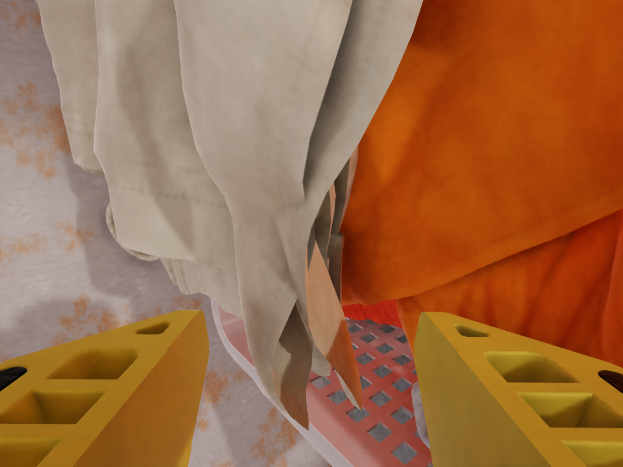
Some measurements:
sensor-to-beige shorts seen at (x=158, y=87) distance: 5.3 inches
sensor-to-point at (x=297, y=18) distance: 2.8 inches
sensor-to-point at (x=233, y=155) distance: 3.6 inches
sensor-to-point at (x=13, y=167) distance: 10.6 inches
